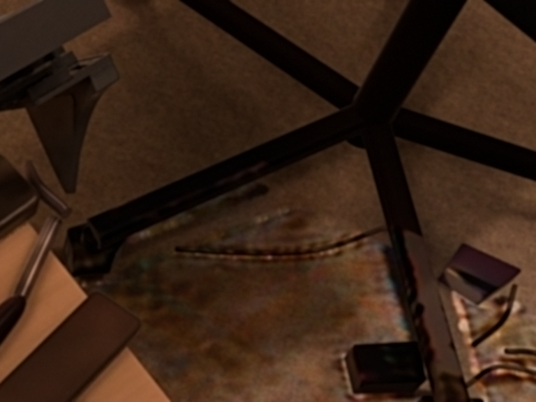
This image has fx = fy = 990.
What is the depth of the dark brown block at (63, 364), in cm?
59.4
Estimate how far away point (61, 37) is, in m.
0.522
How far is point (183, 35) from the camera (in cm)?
142.2
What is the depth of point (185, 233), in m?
1.238
